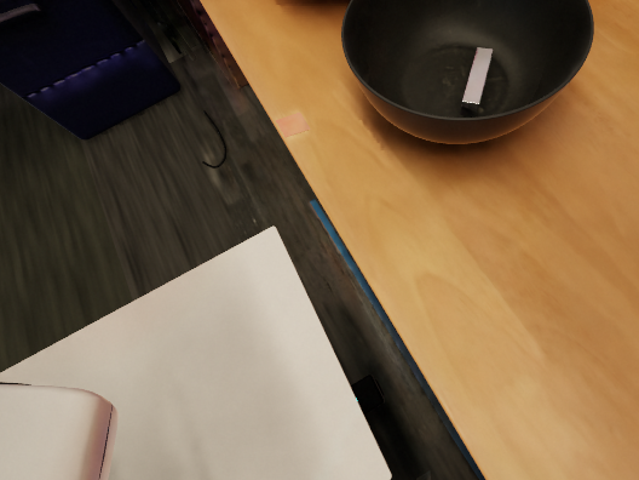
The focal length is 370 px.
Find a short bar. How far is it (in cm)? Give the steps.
Pixel: (479, 79)
Edge pixels: (467, 116), (485, 48)
Span in the image = √((485 − 467)² + (116 − 48)²) = 70 px
True span ≈ 6.0 cm
Distance = focal length × true span ÷ span in the image = 370 × 6.0 ÷ 70 = 31.7 cm
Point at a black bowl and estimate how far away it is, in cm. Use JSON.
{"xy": [401, 50], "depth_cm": 33.1}
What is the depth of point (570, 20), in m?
0.270
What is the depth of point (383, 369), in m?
0.921
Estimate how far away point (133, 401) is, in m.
0.271
